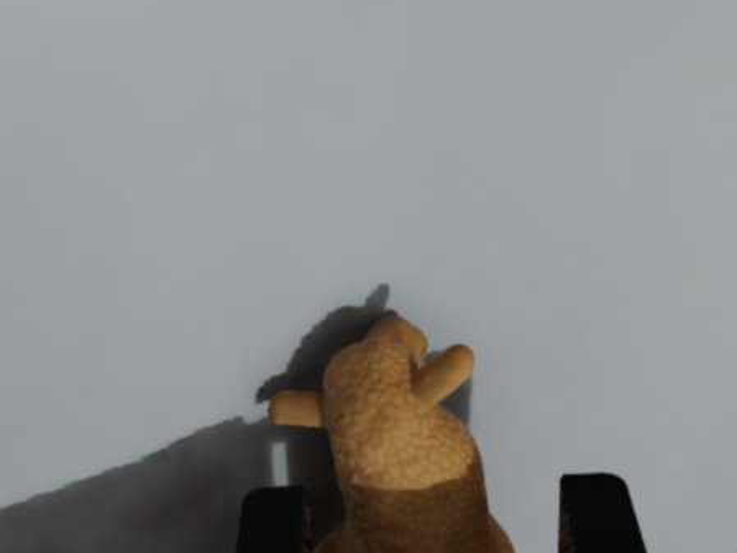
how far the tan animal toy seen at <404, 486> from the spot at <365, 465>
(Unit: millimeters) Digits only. 6
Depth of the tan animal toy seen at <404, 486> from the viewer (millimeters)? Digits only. 170
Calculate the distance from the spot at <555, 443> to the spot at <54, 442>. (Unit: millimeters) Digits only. 92
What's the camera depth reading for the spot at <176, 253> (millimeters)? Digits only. 166
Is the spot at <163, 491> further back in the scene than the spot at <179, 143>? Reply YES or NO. YES.
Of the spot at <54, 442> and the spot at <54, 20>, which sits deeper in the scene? spot at <54, 442>
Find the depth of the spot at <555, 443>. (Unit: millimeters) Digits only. 229
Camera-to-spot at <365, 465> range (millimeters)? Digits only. 171
